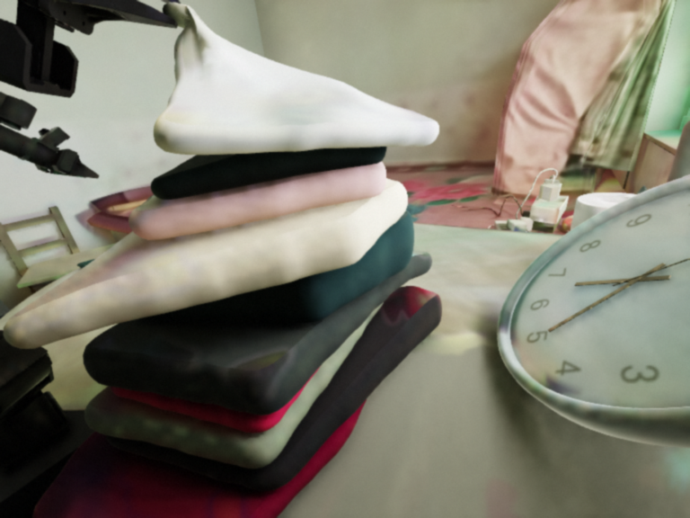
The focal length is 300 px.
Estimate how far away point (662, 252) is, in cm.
30.4
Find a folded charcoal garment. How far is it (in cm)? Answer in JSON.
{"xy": [228, 366], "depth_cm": 21.8}
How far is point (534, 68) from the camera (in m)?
1.310
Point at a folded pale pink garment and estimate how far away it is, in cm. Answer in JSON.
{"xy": [175, 216], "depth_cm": 21.5}
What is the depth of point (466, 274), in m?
0.580
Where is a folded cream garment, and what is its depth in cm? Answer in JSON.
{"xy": [272, 243], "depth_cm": 20.1}
